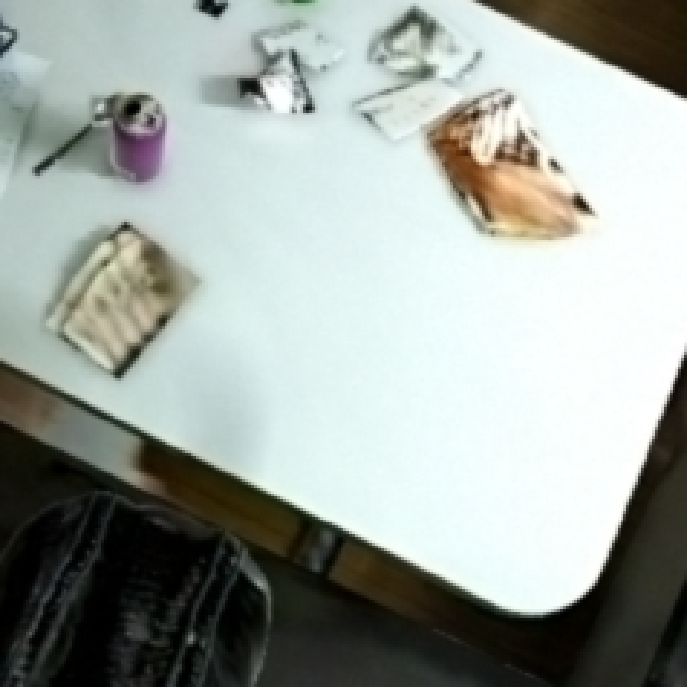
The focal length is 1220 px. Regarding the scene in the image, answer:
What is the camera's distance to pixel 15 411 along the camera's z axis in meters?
2.164

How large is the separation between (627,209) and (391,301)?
36.3 centimetres

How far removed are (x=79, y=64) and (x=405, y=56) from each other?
1.429 ft

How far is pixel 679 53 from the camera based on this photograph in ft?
8.842

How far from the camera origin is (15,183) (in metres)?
1.521

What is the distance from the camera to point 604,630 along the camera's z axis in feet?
7.033

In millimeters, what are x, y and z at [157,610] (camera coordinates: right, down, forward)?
(-207, 296, 1335)

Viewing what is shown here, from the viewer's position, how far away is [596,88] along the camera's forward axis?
1728 mm

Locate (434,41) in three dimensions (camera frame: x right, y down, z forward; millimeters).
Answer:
(123, -410, 1690)

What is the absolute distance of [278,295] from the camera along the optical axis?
153.5cm

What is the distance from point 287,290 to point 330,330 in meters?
0.075

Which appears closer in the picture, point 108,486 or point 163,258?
point 163,258

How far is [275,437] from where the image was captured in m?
1.472

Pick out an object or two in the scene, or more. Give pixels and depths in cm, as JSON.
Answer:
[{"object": "flat orange-brown slab", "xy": [521, 165], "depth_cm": 164.3}]

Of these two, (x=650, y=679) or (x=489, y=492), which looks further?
(x=650, y=679)

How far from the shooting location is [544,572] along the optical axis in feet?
4.848

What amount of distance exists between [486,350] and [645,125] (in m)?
0.420
